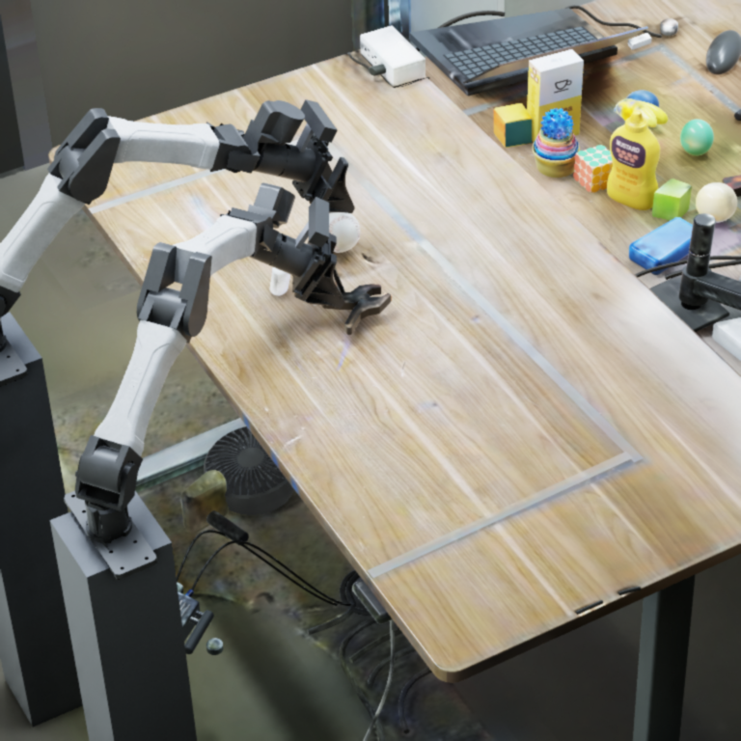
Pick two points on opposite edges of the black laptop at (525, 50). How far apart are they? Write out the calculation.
Actual size ≈ 41.3 cm
Edge pixels: (435, 64), (637, 33)
Apparent size = √((637 − 435)² + (64 − 33)²) = 204 px
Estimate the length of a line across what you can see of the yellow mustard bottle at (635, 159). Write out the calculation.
Actual size ≈ 8.6 cm
Edge pixels: (611, 158), (657, 161)
Apparent size = √((657 − 611)² + (161 − 158)²) = 46 px
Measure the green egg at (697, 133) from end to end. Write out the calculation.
Actual size ≈ 6.6 cm
Edge pixels: (697, 119), (697, 155)
Apparent size = 155 − 119 = 36 px
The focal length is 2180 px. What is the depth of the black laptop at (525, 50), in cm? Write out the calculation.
Depth = focal length × actual size / apparent size = 2180 × 41.3 / 204 = 441.3 cm
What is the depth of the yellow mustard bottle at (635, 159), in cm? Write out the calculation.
Depth = focal length × actual size / apparent size = 2180 × 8.6 / 46 = 407.6 cm
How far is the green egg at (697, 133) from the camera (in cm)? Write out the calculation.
Depth = focal length × actual size / apparent size = 2180 × 6.6 / 36 = 399.7 cm
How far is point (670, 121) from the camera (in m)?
4.184
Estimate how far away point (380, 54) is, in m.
4.203
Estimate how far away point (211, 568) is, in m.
4.454
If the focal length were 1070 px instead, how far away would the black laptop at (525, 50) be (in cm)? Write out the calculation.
Depth = focal length × actual size / apparent size = 1070 × 41.3 / 204 = 216.6 cm
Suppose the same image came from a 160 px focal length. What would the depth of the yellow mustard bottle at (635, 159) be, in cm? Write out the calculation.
Depth = focal length × actual size / apparent size = 160 × 8.6 / 46 = 29.9 cm
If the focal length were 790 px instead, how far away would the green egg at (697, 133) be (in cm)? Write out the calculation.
Depth = focal length × actual size / apparent size = 790 × 6.6 / 36 = 144.8 cm
